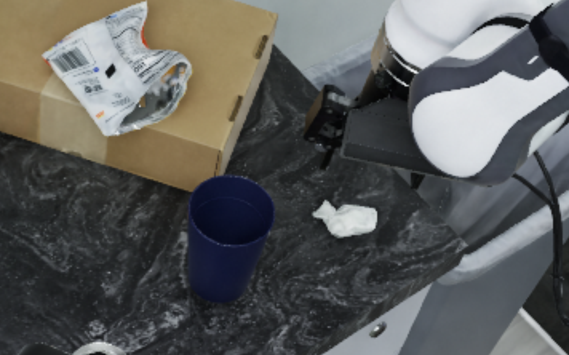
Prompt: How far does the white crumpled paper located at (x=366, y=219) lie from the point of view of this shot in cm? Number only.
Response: 119.1

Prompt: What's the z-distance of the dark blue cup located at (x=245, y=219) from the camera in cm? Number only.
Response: 111.2

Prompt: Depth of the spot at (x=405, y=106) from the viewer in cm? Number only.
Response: 94.9

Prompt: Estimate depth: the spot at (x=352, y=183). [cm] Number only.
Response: 124.2

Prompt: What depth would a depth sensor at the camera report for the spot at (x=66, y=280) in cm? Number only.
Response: 111.5

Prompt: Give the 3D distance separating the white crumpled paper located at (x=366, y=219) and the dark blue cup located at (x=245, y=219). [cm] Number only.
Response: 14.8

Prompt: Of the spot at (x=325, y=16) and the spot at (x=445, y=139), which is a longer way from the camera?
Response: spot at (x=325, y=16)

